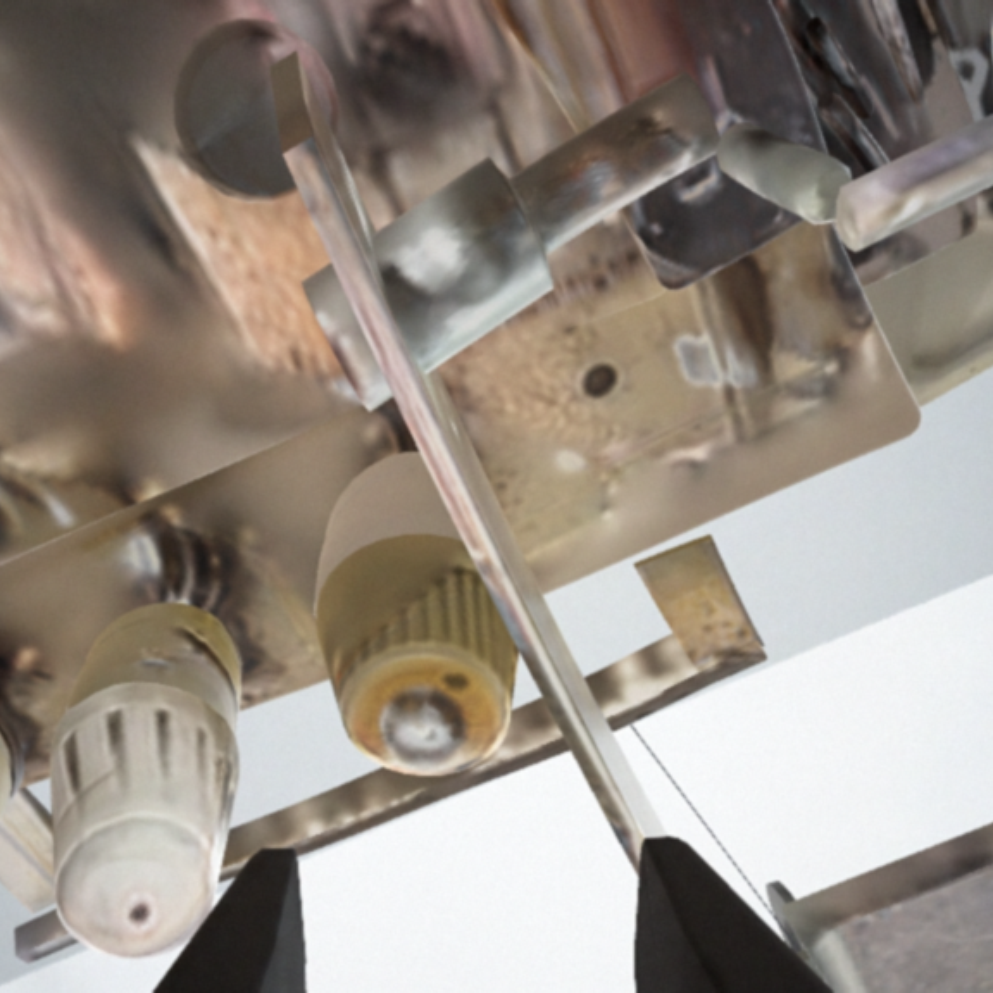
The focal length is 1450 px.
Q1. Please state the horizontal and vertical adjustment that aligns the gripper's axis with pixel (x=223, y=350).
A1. left: 2.4cm and up: 2.0cm

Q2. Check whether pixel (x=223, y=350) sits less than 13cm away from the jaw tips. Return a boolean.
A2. true

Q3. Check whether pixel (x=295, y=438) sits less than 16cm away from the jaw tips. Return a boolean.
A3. true

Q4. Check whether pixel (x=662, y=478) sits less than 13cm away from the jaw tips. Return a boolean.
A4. true

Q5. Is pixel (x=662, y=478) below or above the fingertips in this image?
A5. above

